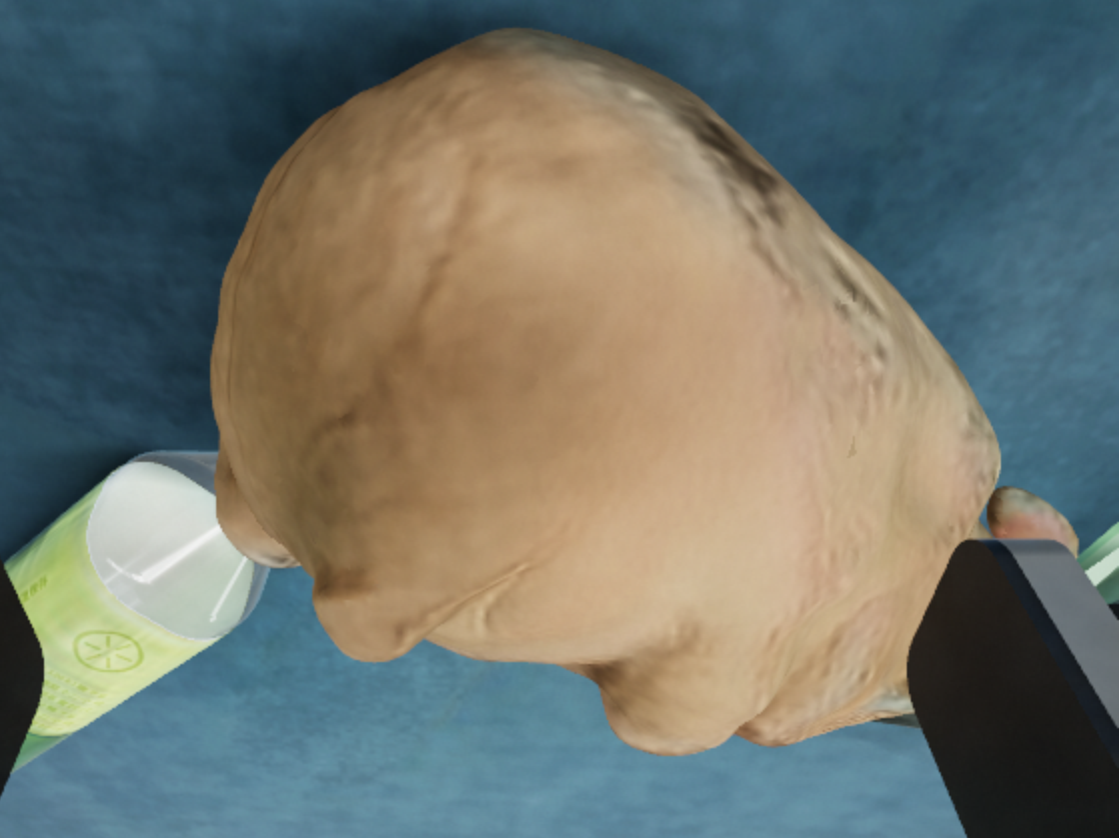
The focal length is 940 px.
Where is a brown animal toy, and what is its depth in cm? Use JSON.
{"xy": [401, 401], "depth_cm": 14.8}
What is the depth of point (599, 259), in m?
0.15
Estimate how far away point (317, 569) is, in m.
0.17
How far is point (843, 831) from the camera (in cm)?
48.4
